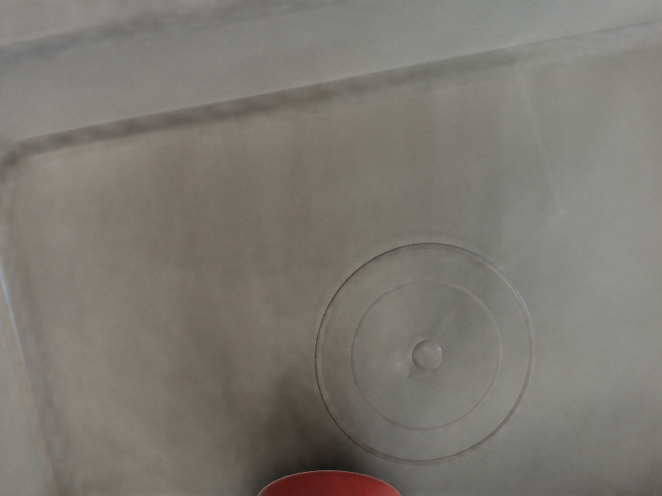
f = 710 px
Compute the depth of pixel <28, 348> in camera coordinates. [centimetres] 16.2 centimetres
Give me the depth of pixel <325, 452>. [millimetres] 174 millimetres
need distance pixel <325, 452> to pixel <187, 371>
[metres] 0.039 metres
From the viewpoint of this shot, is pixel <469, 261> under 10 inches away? yes
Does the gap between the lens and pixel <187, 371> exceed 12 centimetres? yes
